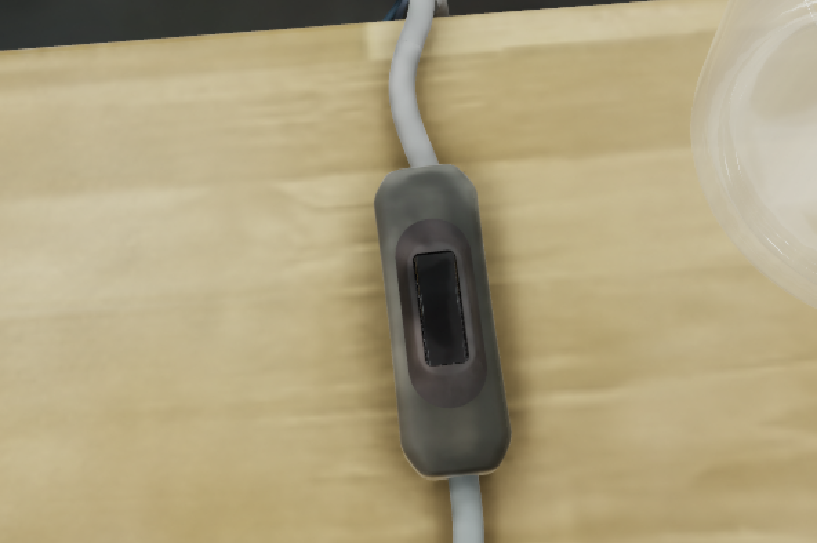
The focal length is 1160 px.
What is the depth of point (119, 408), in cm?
24.8
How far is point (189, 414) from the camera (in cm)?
24.6
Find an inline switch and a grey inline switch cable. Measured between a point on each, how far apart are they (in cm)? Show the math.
Inline switch: at (461, 350), depth ≈ 22.4 cm
Grey inline switch cable: at (407, 112), depth ≈ 25.7 cm
Offset across the image ≈ 4.7 cm
Depth offset = 25.7 − 22.4 = 3.3 cm
Total distance = √(offset across the image² + depth offset²) = √(4.7² + 3.3²) = 5.7 cm
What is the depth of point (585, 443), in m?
0.235
